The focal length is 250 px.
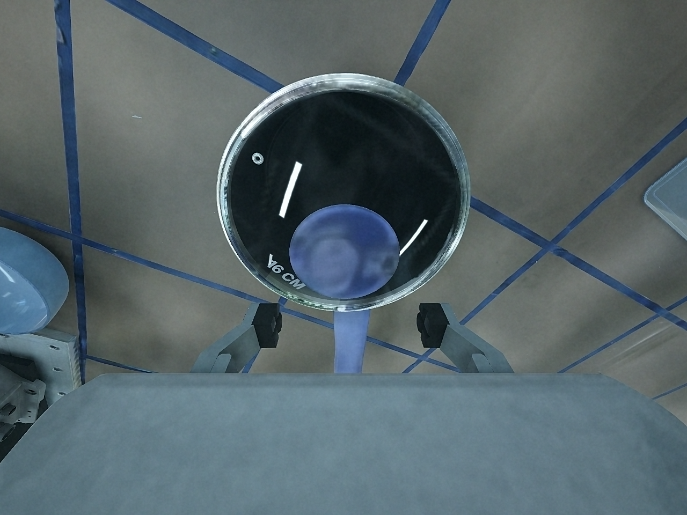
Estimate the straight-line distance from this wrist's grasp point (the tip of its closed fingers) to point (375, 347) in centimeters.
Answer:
28.3

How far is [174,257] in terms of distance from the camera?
30.1cm

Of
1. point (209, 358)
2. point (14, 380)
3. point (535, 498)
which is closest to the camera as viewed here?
point (535, 498)

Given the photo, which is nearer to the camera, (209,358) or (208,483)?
(208,483)

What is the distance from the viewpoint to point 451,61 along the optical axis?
0.657ft

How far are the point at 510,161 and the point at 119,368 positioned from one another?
628 millimetres

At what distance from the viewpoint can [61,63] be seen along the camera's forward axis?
199 mm

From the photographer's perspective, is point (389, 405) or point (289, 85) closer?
point (389, 405)

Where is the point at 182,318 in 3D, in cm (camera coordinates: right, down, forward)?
(-22.9, 8.6, 35.8)

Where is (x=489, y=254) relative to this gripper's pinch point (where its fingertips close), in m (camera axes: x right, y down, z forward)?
(0.170, -0.033, 0.159)

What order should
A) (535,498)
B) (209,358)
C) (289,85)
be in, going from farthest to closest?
(289,85)
(209,358)
(535,498)

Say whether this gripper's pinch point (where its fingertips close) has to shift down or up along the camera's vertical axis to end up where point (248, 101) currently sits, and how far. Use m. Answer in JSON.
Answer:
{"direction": "up", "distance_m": 0.162}

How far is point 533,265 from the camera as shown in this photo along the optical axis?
31.1cm

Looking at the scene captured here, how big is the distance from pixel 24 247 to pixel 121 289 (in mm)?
95

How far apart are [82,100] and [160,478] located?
29.6 centimetres

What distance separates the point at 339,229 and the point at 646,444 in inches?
4.99

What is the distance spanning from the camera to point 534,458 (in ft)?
0.23

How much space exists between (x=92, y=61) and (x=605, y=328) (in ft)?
2.18

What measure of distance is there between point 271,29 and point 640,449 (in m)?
0.29

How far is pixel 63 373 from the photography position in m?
0.40

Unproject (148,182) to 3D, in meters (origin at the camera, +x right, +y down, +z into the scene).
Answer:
(-0.195, -0.075, 0.251)

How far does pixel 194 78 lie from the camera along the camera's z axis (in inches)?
8.07

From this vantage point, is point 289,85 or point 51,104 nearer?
point 289,85

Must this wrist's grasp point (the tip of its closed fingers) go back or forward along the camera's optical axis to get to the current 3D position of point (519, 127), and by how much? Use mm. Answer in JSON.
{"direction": "forward", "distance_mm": 85}

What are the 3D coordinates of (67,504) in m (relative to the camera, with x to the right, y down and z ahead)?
(-0.067, 0.060, 0.062)

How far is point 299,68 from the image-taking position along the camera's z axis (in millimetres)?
202

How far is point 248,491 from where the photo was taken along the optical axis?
0.209 ft
